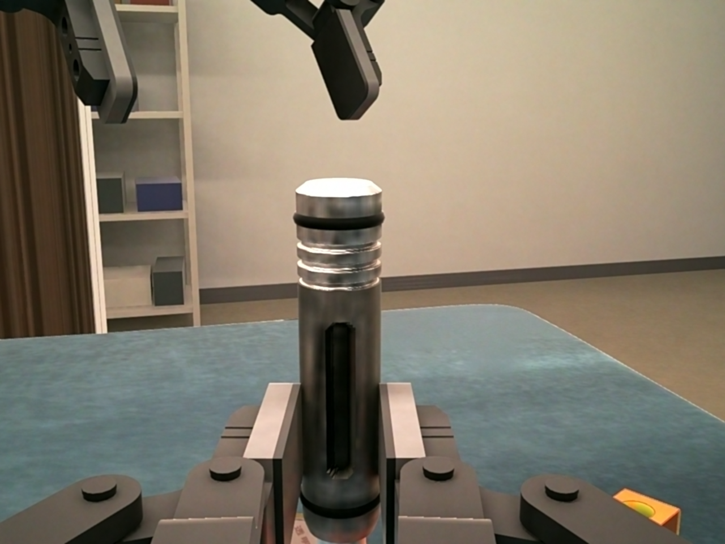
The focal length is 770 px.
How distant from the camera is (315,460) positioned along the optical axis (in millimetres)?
162

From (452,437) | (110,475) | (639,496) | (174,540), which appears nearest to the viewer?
(174,540)

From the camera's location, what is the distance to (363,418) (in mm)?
159

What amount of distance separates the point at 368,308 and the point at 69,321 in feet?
4.087

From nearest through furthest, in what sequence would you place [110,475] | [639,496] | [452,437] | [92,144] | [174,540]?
1. [174,540]
2. [110,475]
3. [452,437]
4. [639,496]
5. [92,144]

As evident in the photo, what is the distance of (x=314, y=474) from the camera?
0.534 feet

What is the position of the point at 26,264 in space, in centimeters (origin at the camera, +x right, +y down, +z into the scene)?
(-53.3, -1.1, 121.8)

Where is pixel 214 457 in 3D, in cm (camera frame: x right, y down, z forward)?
(-2.6, 3.3, 13.7)

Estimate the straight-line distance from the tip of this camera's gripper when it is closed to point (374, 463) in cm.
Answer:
1.1

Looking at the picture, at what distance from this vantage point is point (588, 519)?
0.108 metres

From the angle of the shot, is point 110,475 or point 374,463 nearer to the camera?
point 110,475

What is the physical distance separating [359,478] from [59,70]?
122.2 cm

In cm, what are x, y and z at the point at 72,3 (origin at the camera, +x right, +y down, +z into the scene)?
(-9.0, -8.4, 23.9)

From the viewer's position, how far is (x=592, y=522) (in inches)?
4.24

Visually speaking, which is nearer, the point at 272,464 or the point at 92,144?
the point at 272,464

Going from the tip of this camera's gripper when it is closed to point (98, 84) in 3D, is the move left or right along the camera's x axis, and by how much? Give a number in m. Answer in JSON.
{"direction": "left", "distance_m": 0.076}

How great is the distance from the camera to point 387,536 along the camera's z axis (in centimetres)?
13.2

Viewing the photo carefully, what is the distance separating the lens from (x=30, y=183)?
1.206m

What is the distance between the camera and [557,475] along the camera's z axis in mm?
120

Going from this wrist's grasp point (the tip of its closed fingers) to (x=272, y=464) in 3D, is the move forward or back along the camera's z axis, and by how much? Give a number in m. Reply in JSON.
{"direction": "back", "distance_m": 0.031}

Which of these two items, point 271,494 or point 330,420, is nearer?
point 271,494

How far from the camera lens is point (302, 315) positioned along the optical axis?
0.514ft

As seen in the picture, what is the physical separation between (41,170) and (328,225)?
1195 mm

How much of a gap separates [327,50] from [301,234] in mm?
167

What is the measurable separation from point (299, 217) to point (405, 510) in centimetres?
6.3

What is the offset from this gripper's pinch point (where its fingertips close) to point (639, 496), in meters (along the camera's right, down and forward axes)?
(0.112, 0.052, 0.137)

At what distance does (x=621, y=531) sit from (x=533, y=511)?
13mm
